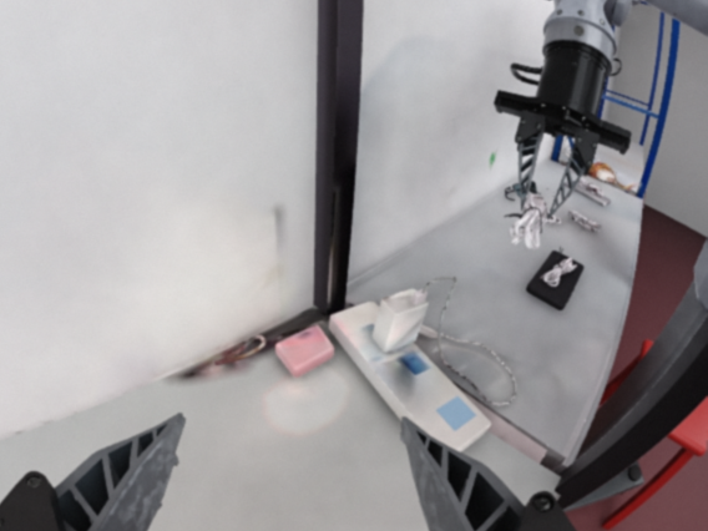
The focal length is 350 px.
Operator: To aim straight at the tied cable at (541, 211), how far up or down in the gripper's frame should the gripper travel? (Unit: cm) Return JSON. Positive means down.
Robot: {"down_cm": -6.8}
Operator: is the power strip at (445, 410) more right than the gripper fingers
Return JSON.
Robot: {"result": true}
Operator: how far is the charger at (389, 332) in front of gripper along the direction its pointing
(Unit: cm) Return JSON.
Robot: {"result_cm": 21.7}
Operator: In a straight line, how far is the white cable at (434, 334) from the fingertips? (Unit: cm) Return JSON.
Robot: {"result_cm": 33.5}
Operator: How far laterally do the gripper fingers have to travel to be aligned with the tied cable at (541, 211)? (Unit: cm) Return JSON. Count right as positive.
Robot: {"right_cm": 20.7}
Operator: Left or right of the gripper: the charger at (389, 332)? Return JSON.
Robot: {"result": "right"}
